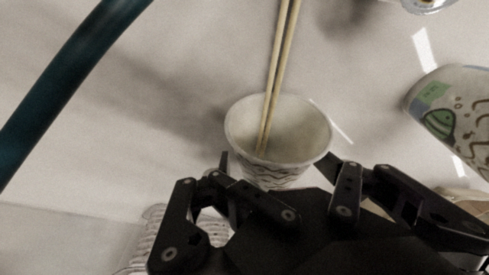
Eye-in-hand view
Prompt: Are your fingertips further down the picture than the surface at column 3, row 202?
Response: no

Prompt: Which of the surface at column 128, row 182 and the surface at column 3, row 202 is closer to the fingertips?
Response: surface at column 128, row 182

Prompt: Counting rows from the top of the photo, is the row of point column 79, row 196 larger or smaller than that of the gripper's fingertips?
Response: larger

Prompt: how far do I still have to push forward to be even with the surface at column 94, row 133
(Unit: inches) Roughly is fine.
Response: 1

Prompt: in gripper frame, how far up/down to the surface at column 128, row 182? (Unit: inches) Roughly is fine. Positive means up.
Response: -3

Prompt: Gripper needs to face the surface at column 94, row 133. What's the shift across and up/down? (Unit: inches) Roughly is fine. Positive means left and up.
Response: (8, 1)

